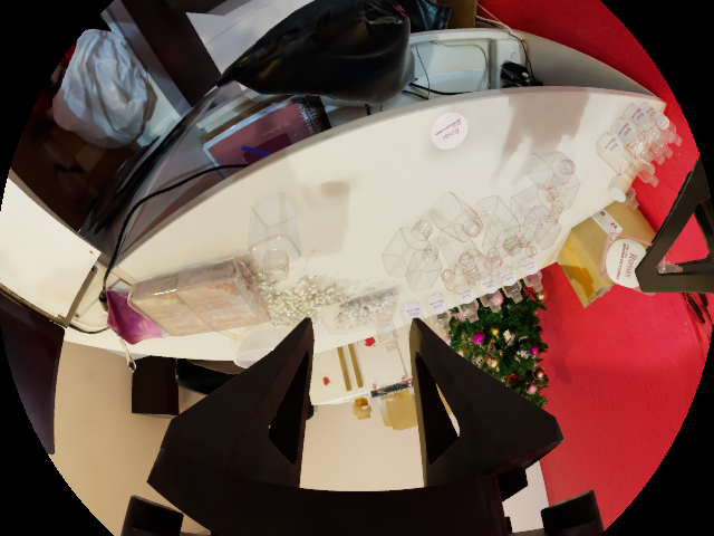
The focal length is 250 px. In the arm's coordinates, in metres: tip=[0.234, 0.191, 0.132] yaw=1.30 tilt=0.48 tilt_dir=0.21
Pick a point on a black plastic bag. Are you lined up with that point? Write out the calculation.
Black plastic bag: pixel (321, 51)
Where the gripper would land: (326, 187)
Offset right in the picture ≈ 0.024 m, ignoring height (the point only appears left of the landing spot because of the viewpoint)
Offset up in the picture ≈ 0.075 m
Picture right, in the arm's axes = (cos(yaw), sin(yaw)) = (cos(1.30), sin(1.30)) = (0.267, 0.964)
Picture up, in the arm's axes = (-sin(yaw), cos(yaw)) = (-0.964, 0.267)
Move = offset right * picture right + offset up * picture up = 0.024 * (0.267, 0.964) + 0.075 * (-0.964, 0.267) = (-0.066, 0.043) m
New position = tip + move = (0.234, 0.191) + (-0.066, 0.043) = (0.168, 0.234) m
Length of the move = sqrt((-0.066)^2 + 0.043^2) = 0.079 m
Lined up (within 0.02 m)? 0.079 >= 0.02, so no
